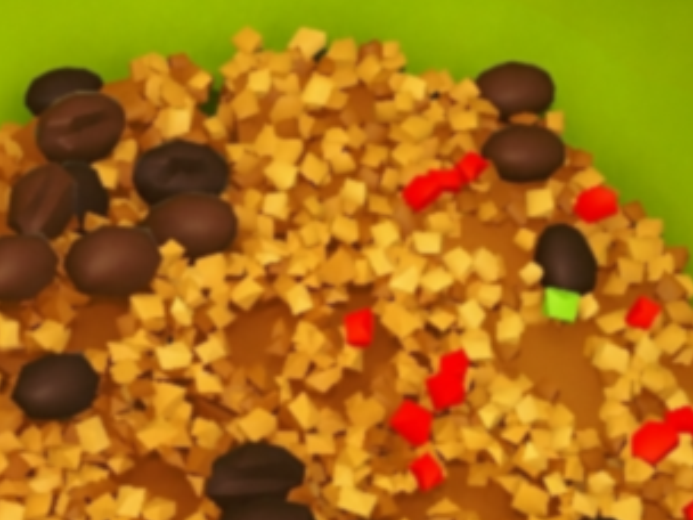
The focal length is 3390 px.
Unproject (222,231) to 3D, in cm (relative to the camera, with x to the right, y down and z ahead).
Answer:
(-1.3, -0.3, 35.4)

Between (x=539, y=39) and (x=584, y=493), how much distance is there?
5.6 cm

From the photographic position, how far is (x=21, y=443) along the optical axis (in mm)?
338

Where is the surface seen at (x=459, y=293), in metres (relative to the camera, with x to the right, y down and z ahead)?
(0.012, 0.004, 0.361)

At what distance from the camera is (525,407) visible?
35.3 cm

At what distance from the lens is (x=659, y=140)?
14.72 inches

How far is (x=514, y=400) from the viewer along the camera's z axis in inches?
13.90

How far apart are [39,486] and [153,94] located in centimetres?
5.3

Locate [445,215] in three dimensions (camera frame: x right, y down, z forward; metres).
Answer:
(0.011, -0.005, 0.364)

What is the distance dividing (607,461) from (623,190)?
3.5 cm

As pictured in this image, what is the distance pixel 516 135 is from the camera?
369mm

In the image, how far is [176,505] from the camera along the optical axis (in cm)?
34.4

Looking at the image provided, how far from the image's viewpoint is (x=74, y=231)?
1.159 ft

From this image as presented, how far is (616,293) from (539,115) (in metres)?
0.025

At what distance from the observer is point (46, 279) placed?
34.3 centimetres

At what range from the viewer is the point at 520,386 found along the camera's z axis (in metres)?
0.356
